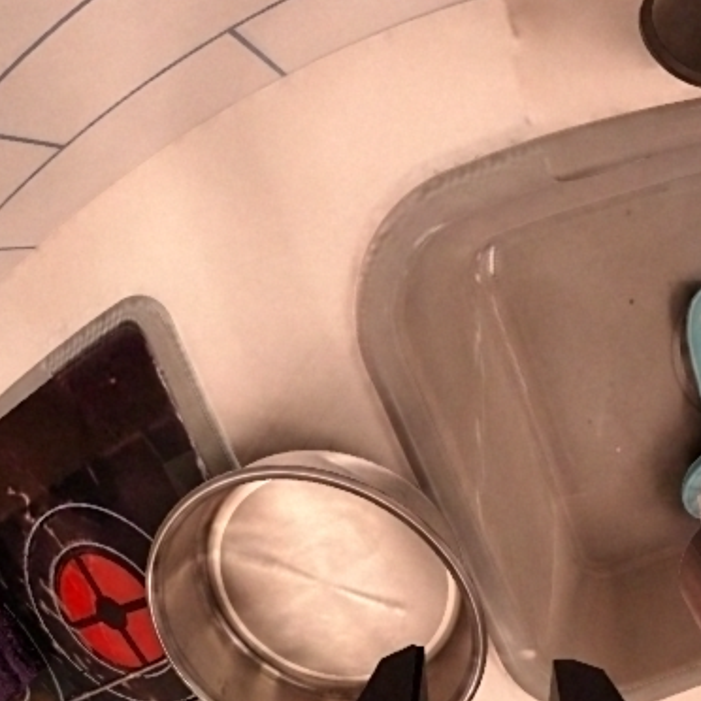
1. What is the distance between the camera and the silver metal pot near column 262, row 630?
The camera is 17.3 cm from the silver metal pot near column 262, row 630.
2. The surface at column 400, row 289 and the surface at column 566, row 328: how much farther off is the second one?
About 5.5 cm.
3. Given the surface at column 149, row 460 and the surface at column 400, row 51, return the one closer to the camera.
The surface at column 400, row 51, I think.
4. What is the distance between the camera and the surface at column 434, row 517?
14.1 cm from the camera.
5. So how far away from us is the surface at column 426, row 383 in this picture?
About 15.4 cm from the camera.
